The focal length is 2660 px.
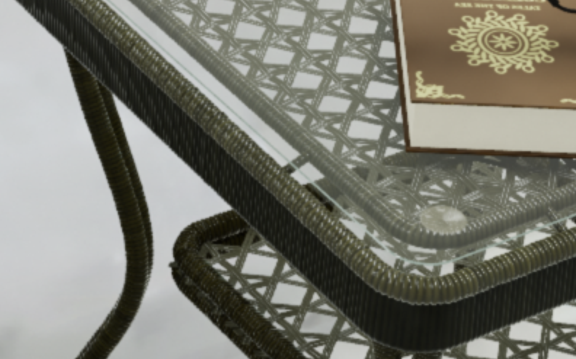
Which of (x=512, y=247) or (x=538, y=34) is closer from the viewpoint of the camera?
(x=538, y=34)

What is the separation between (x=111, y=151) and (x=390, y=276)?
1.807ft

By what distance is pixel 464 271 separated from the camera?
1.826 metres

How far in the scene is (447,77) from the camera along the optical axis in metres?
1.939

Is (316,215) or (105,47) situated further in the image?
(105,47)

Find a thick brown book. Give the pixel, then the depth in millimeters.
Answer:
(527, 92), 1930 millimeters

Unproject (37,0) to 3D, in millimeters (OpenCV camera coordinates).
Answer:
(-202, -144, 2146)

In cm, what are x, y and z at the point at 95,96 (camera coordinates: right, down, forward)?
(-16.5, -7.1, 228.5)

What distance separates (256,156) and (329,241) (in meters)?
0.103

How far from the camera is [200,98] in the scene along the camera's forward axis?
1975 mm

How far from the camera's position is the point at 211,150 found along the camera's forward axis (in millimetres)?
1969

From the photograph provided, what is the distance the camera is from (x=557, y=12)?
79.67 inches

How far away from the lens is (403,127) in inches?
77.17

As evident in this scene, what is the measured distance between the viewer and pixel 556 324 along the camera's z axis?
7.630 feet

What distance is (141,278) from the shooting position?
2383mm

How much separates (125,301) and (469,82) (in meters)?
0.571

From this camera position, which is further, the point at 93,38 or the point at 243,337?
the point at 243,337

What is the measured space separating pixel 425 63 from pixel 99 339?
59.9 centimetres
